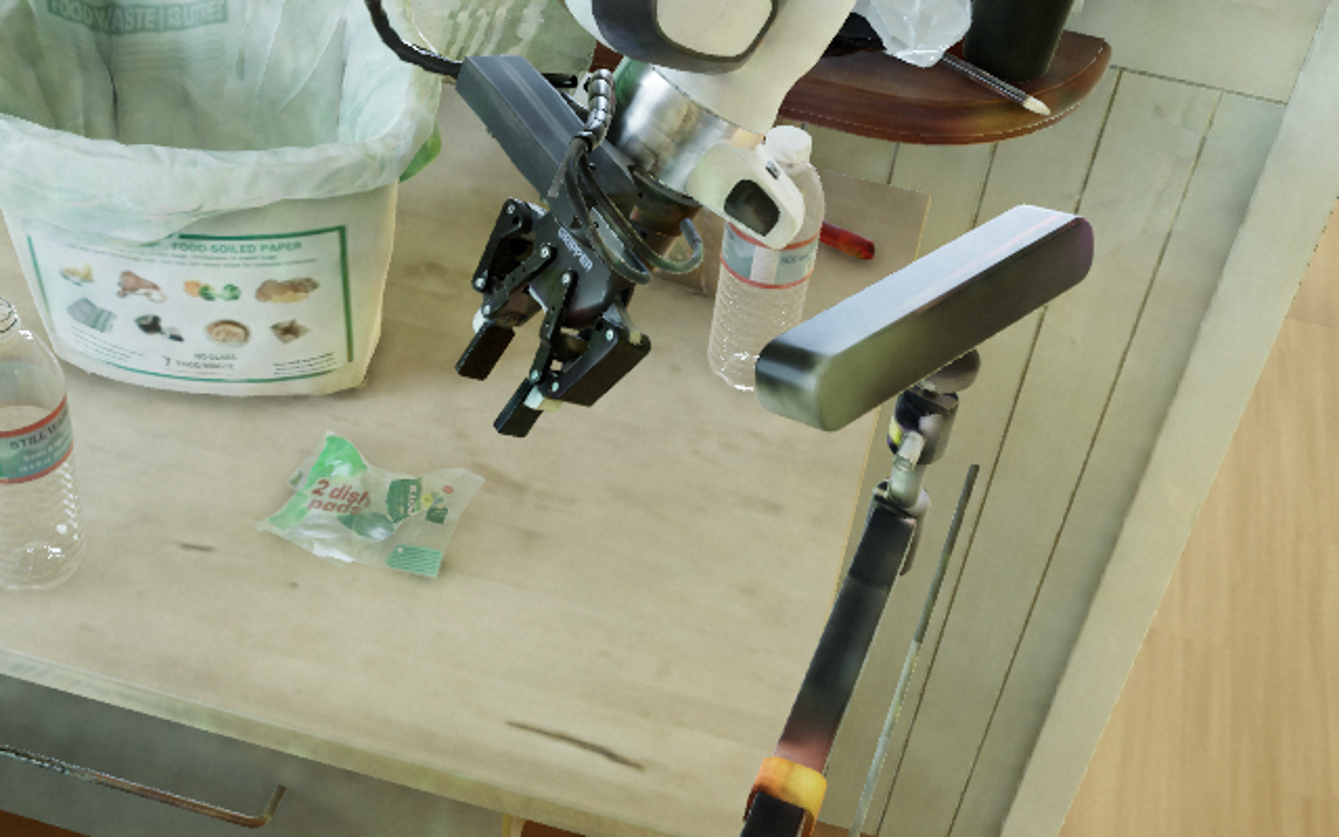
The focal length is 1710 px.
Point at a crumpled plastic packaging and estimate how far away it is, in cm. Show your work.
Position in the image: (352, 515)
Opposite edges: (295, 468), (449, 541)
Apparent size = √((449 − 295)² + (541 − 468)²) = 170 px
Physical size ≈ 11.0 cm
Depth = focal length × physical size ÷ apparent size = 1710 × 11.0 ÷ 170 = 110.6 cm
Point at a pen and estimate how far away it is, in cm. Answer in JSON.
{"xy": [1017, 95], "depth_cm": 120.7}
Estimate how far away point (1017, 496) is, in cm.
160.2
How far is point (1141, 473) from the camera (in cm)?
154.9
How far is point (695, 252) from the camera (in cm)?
88.0
